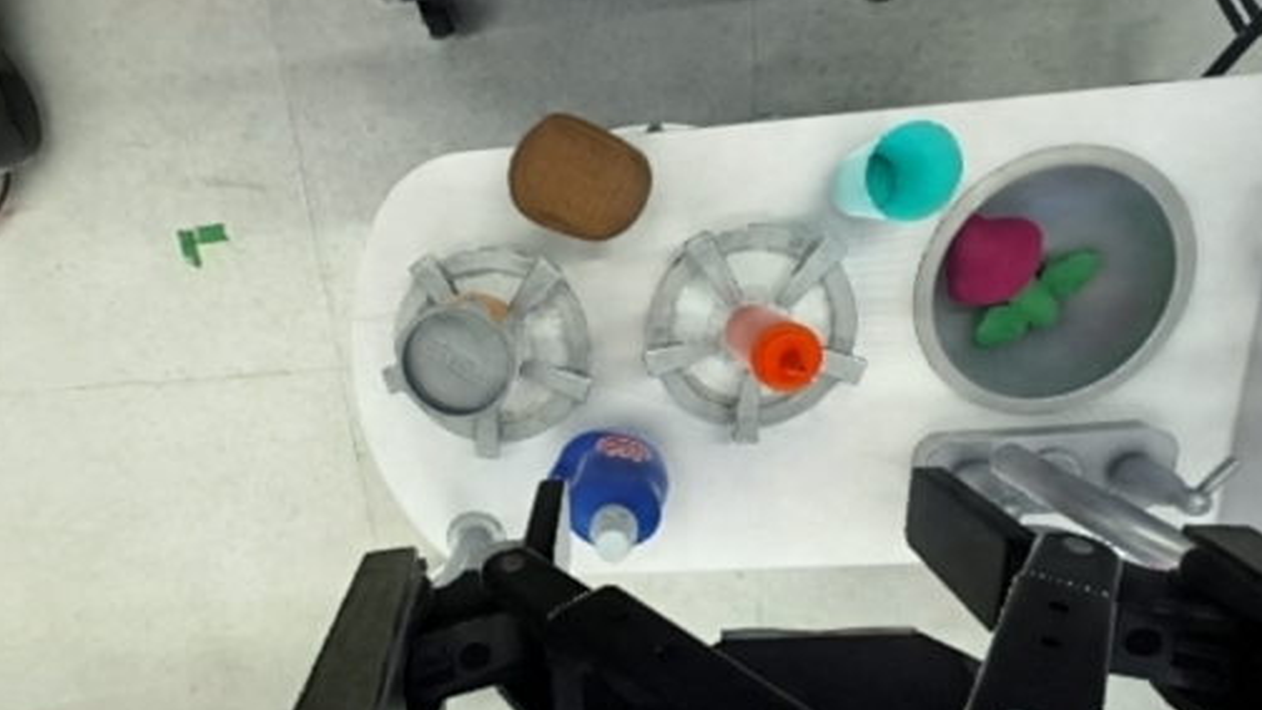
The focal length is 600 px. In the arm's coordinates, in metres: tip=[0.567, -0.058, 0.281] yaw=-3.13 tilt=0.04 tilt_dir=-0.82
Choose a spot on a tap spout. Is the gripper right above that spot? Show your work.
Tap spout: pixel (1090, 505)
Where the gripper would land: (668, 343)
Offset right in the picture ≈ 0.174 m
Offset up in the picture ≈ -0.056 m
Picture right, in the arm's axes = (cos(yaw), sin(yaw)) = (cos(-3.13), sin(-3.13)) = (-1.000, -0.012)
Picture up, in the arm's axes = (-sin(yaw), cos(yaw)) = (0.012, -1.000)
Move = offset right · picture right + offset up · picture up = 0.174 · (-1.000, -0.012) + (-0.056) · (0.012, -1.000) = (-0.175, 0.054) m
Target = tip + move = (0.567, -0.058) + (-0.175, 0.054) = (0.392, -0.004) m
Length of the move = √((-0.175)² + 0.054²) = 0.183 m
Lined up (within 0.02 m)? 0.183 ≥ 0.02, so no
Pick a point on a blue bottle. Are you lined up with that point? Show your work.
Blue bottle: pixel (636, 480)
Where the gripper would land: (668, 343)
Offset right in the picture ≈ -0.023 m
Offset up in the picture ≈ -0.065 m
Picture right, in the arm's axes = (cos(yaw), sin(yaw)) = (cos(-3.13), sin(-3.13)) = (-1.000, -0.012)
Picture up, in the arm's axes = (-sin(yaw), cos(yaw)) = (0.012, -1.000)
Move = offset right · picture right + offset up · picture up = -0.023 · (-1.000, -0.012) + (-0.065) · (0.012, -1.000) = (0.022, 0.065) m
Target = tip + move = (0.567, -0.058) + (0.022, 0.065) = (0.589, 0.007) m
Length of the move = √(0.022² + 0.065²) = 0.069 m
Lined up (within 0.02 m)? 0.069 ≥ 0.02, so no
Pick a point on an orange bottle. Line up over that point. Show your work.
Orange bottle: pixel (771, 344)
Where the gripper would land: (668, 343)
Offset right in the picture ≈ 0.044 m
Offset up in the picture ≈ 0.013 m
Picture right, in the arm's axes = (cos(yaw), sin(yaw)) = (cos(-3.13), sin(-3.13)) = (-1.000, -0.012)
Picture up, in the arm's axes = (-sin(yaw), cos(yaw)) = (0.012, -1.000)
Move = offset right · picture right + offset up · picture up = 0.044 · (-1.000, -0.012) + 0.013 · (0.012, -1.000) = (-0.044, -0.014) m
Target = tip + move = (0.567, -0.058) + (-0.044, -0.014) = (0.523, -0.072) m
Length of the move = √((-0.044)² + (-0.014)²) = 0.046 m
Lined up before moving (within 0.02 m)? 0.046 ≥ 0.02, so no
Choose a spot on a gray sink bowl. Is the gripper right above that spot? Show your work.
Gray sink bowl: pixel (1130, 211)
Where the gripper would land: (668, 343)
Offset right in the picture ≈ 0.291 m
Offset up in the picture ≈ 0.066 m
Picture right, in the arm's axes = (cos(yaw), sin(yaw)) = (cos(-3.13), sin(-3.13)) = (-1.000, -0.012)
Picture up, in the arm's axes = (-sin(yaw), cos(yaw)) = (0.012, -1.000)
Move = offset right · picture right + offset up · picture up = 0.291 · (-1.000, -0.012) + 0.066 · (0.012, -1.000) = (-0.290, -0.069) m
Target = tip + move = (0.567, -0.058) + (-0.290, -0.069) = (0.277, -0.127) m
Length of the move = √((-0.290)² + (-0.069)²) = 0.298 m
Lined up (within 0.02 m)? 0.298 ≥ 0.02, so no
